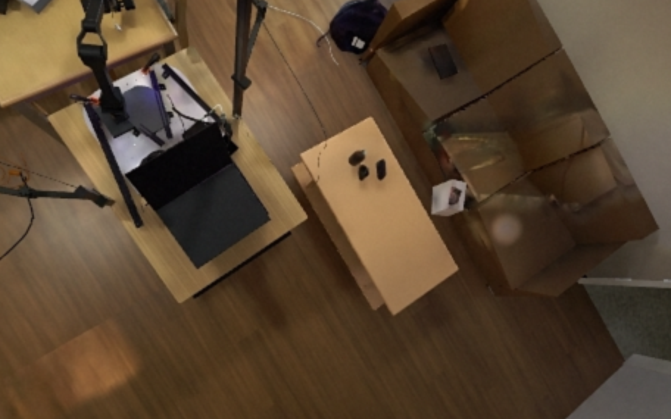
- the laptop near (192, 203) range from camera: 165 cm
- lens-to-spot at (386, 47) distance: 261 cm
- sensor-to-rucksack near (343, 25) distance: 274 cm
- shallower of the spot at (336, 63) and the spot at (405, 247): The spot at (405, 247)
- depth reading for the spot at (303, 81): 279 cm
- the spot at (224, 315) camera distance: 244 cm
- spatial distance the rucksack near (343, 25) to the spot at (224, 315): 203 cm
